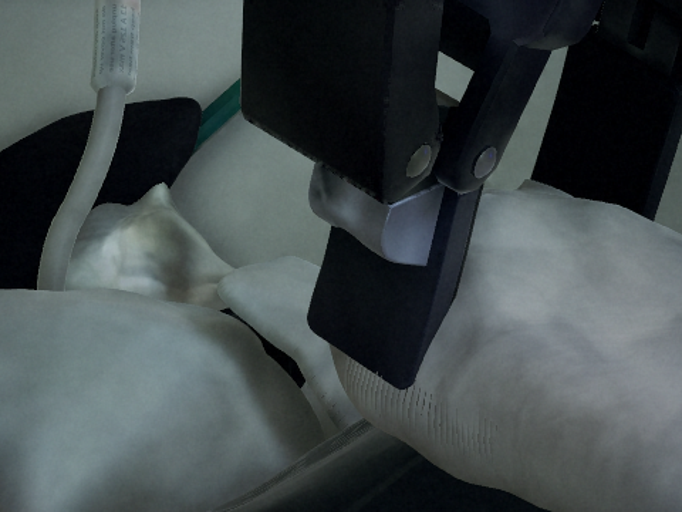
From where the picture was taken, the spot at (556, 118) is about 52.2 centimetres away.
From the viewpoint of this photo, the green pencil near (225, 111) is 88.1 centimetres away.
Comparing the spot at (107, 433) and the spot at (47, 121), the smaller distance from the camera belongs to the spot at (107, 433).
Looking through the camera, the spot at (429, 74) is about 43.2 centimetres away.
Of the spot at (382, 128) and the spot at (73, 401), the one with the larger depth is the spot at (73, 401).
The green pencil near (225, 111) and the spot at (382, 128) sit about 45.3 centimetres from each other.
